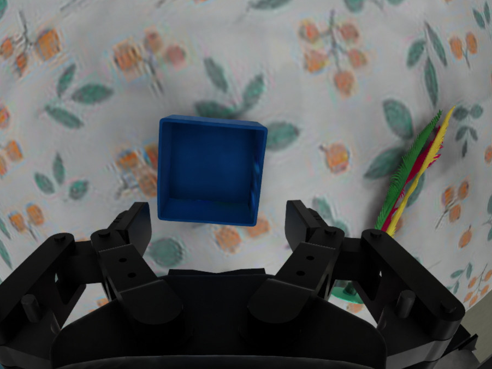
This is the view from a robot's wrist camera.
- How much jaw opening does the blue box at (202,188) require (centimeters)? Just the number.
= 6.1
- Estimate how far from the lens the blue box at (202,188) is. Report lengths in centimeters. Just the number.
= 20.0
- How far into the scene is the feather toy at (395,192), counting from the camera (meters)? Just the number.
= 0.207
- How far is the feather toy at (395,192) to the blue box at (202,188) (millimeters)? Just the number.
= 157
